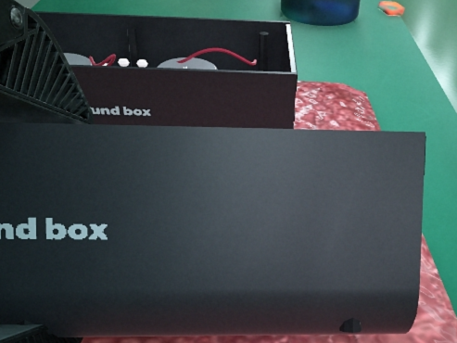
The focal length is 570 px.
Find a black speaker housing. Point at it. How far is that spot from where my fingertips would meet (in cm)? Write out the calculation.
Where the fingertips would meet: at (66, 233), depth ~ 19.4 cm
Black speaker housing: at (222, 235), depth ~ 15.5 cm
Forward = object depth - fingertip depth = 15.5 - 19.4 = -3.9 cm
Right of the fingertips ~ 5.8 cm
Down from the fingertips ~ -0.1 cm
Total distance = sqrt(forward**2 + right**2 + down**2) = sqrt((-3.9)**2 + 5.8**2 + (-0.1)**2) = 7.0 cm
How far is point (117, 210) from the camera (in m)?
0.152
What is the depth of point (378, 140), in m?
0.157
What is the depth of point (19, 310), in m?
0.153
